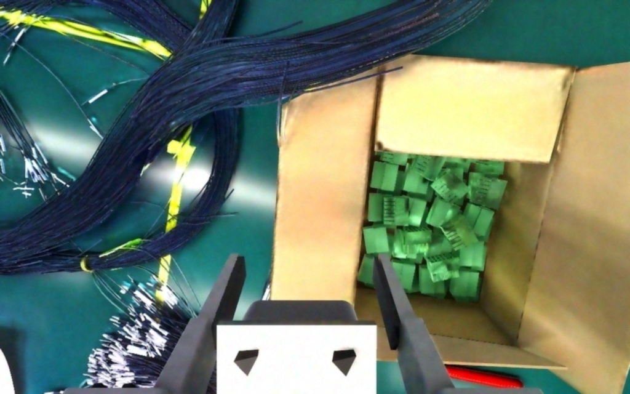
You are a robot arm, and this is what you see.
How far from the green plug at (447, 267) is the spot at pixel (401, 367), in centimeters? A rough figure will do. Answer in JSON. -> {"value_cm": 19}
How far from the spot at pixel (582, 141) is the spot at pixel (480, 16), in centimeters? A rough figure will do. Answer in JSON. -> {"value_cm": 15}
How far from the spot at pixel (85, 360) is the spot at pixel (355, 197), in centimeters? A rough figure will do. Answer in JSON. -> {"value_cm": 39}
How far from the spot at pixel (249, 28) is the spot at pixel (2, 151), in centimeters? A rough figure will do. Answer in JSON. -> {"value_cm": 30}
